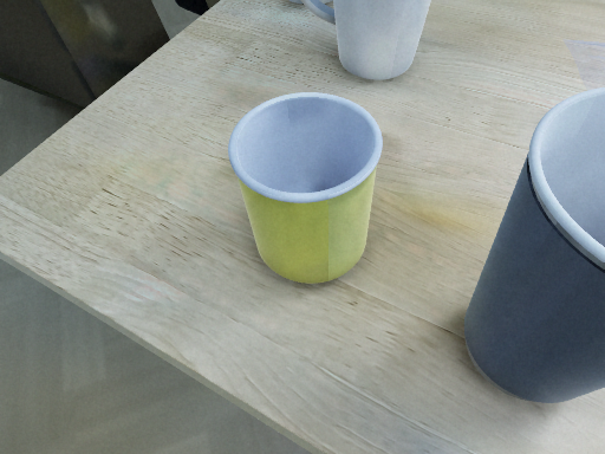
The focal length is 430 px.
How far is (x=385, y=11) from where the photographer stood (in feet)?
1.039

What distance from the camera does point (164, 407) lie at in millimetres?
904

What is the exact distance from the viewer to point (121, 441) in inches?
34.26

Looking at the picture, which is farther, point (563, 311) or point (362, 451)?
point (362, 451)

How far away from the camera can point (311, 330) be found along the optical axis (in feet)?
0.807

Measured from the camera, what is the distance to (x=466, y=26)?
16.36 inches

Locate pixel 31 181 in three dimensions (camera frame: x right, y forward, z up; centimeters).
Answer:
(-20.4, 32.5, 3.4)

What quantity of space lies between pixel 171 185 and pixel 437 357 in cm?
21.3

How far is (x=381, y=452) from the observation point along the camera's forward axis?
20.9 centimetres

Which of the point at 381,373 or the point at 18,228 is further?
the point at 18,228

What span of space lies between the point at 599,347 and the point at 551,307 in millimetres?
19

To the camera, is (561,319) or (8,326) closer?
(561,319)

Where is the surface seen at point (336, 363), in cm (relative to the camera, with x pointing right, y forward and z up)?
(1.8, 23.4, -7.4)

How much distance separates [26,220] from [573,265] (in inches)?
12.84

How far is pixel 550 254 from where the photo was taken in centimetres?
12.8

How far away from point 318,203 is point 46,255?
0.199m

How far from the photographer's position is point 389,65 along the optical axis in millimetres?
358
